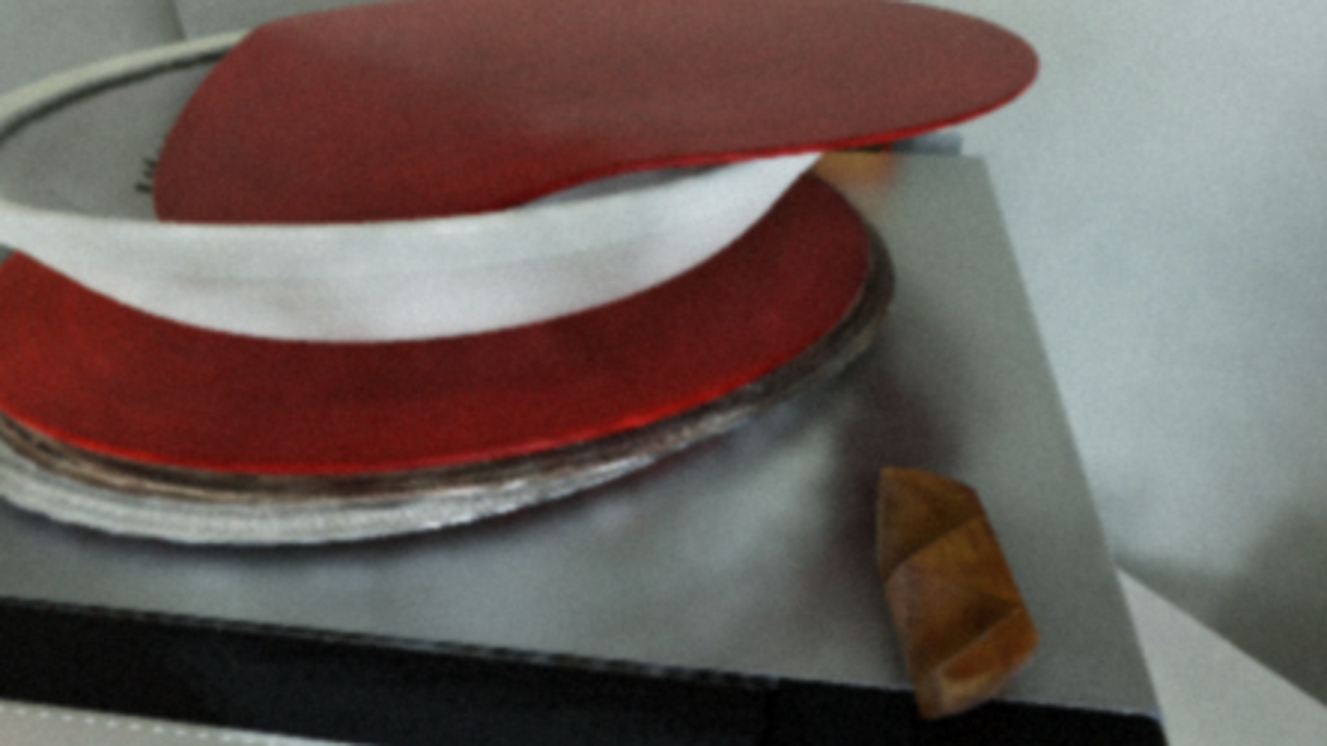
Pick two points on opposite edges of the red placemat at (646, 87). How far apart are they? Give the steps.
Actual size: about 35.7 cm
Edge pixels: (170, 131), (1034, 52)
Apparent size = sqrt((1034 - 170)^2 + (131 - 52)^2) = 868 px
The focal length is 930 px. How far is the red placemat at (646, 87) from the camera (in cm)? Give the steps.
Distance from the camera = focal length * actual size / apparent size = 930 * 35.7 / 868 = 38.2 cm
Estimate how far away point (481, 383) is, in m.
0.308
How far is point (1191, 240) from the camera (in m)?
0.595
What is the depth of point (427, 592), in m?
0.248
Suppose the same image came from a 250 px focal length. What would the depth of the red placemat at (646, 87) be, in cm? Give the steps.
Distance from the camera = focal length * actual size / apparent size = 250 * 35.7 / 868 = 10.3 cm
